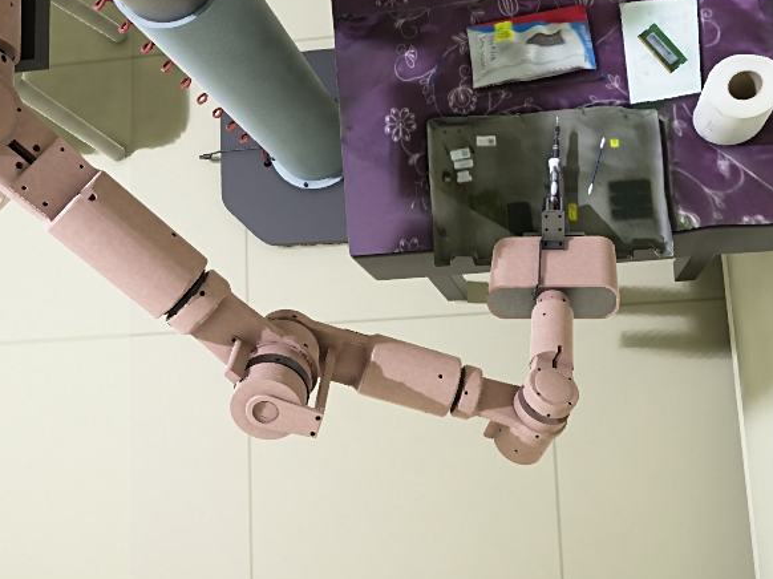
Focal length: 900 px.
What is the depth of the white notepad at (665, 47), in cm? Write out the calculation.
True size: about 9.6 cm
Edge pixels: (625, 52), (698, 44)
Size in the image = sqrt((698 - 625)^2 + (52 - 44)^2) = 73 px
Distance = focal length * true size / size in the image = 900 * 9.6 / 73 = 118.4 cm
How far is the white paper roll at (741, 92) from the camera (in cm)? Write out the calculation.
True size: about 12.2 cm
Edge pixels: (716, 143), (760, 55)
Size in the image = sqrt((760 - 716)^2 + (143 - 55)^2) = 98 px
Distance = focal length * true size / size in the image = 900 * 12.2 / 98 = 112.0 cm
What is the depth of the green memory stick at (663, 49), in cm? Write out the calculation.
True size: about 6.9 cm
Edge pixels: (645, 29), (678, 66)
Size in the image = sqrt((678 - 645)^2 + (66 - 29)^2) = 50 px
Distance = focal length * true size / size in the image = 900 * 6.9 / 50 = 124.2 cm
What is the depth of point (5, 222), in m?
2.143
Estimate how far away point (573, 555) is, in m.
1.875
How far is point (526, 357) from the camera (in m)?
1.940
